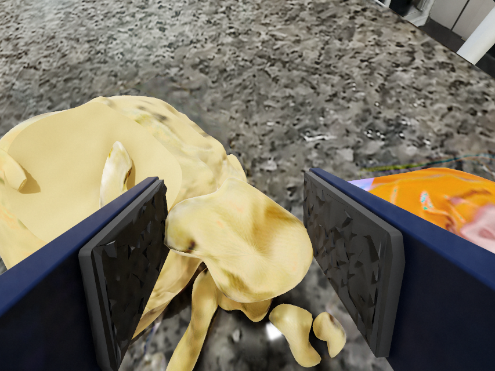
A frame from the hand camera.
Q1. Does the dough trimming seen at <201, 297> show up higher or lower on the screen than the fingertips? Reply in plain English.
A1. In the photo, the dough trimming seen at <201, 297> appears lower than the fingertips.

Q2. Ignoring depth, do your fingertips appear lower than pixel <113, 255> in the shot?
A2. No.

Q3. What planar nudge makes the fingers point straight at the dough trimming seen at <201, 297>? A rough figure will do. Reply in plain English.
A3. It needs 2 centimeters to the left and 7 centimeters down.

